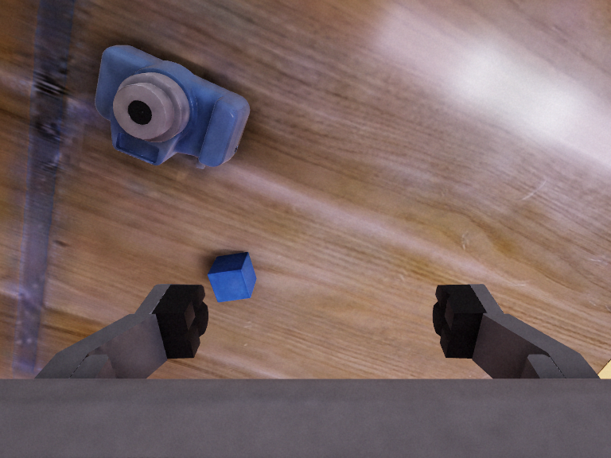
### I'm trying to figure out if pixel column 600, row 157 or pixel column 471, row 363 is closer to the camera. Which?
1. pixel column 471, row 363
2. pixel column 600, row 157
2.

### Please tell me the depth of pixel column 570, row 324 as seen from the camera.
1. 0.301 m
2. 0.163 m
1.

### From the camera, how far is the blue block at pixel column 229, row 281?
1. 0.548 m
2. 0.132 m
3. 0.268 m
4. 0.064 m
3.

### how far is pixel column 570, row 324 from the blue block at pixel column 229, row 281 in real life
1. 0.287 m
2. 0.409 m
1.

